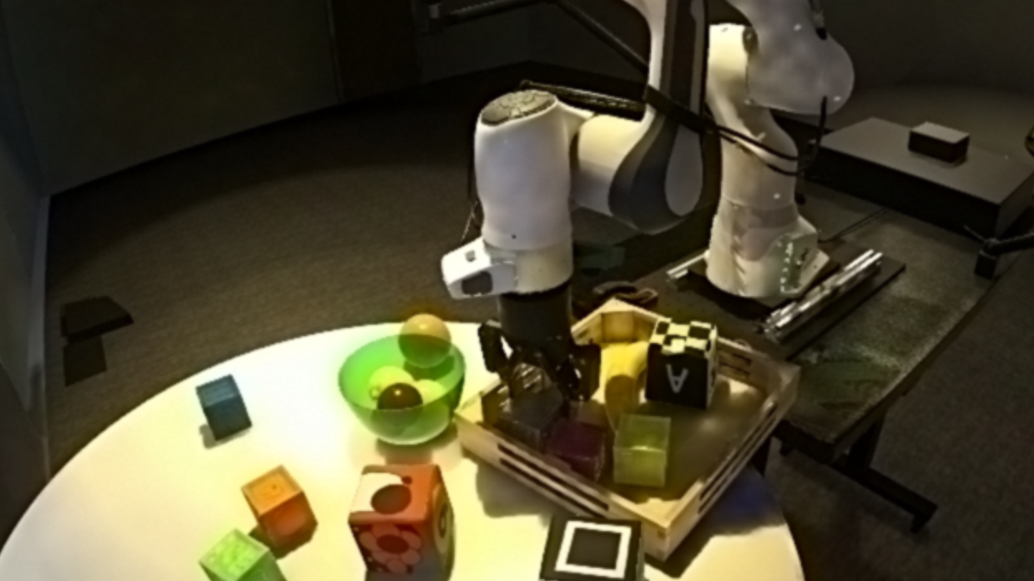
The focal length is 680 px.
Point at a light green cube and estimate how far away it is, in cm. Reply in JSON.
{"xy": [631, 445], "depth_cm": 68.3}
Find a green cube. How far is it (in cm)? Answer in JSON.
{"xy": [252, 566], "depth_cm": 54.3}
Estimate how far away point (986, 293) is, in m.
1.09
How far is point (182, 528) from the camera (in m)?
0.64
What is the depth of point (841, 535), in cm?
186.2
